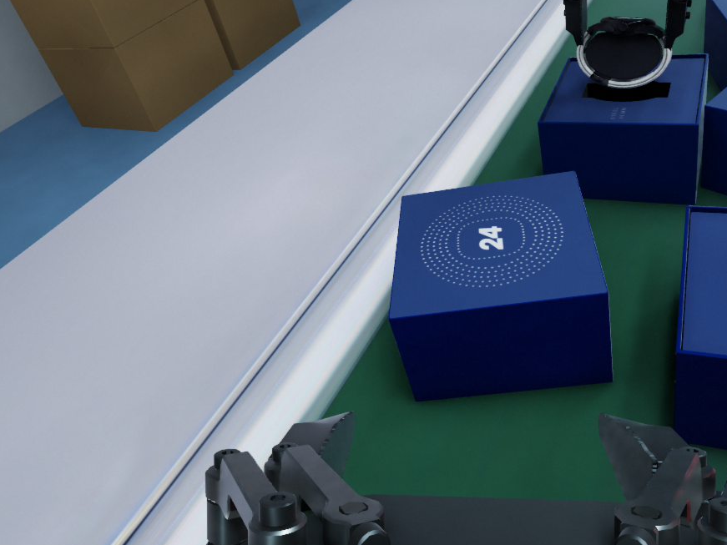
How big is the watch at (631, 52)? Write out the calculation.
Real size ≈ 7.3 cm
Endpoints: (576, 52), (671, 52)
Size in pixels = 671 - 576 = 95 px
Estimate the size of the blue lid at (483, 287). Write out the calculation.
Real size ≈ 12.5 cm
Endpoints: (390, 297), (604, 275)
Size in pixels = √((604 - 390)² + (297 - 275)²) = 215 px
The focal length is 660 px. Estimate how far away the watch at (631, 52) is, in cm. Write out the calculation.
Distance from the camera = focal length · real size / size in pixels = 660 · 7.3 / 95 = 50.7 cm
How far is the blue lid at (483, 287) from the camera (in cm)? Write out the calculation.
Distance from the camera = focal length · real size / size in pixels = 660 · 12.5 / 215 = 38.4 cm
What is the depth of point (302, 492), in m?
0.14
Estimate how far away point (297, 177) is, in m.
0.69
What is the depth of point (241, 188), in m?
0.69
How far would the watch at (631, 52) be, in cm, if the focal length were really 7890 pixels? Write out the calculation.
Distance from the camera = focal length · real size / size in pixels = 7890 · 7.3 / 95 = 606.3 cm
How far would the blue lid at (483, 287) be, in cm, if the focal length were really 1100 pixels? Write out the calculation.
Distance from the camera = focal length · real size / size in pixels = 1100 · 12.5 / 215 = 64.0 cm
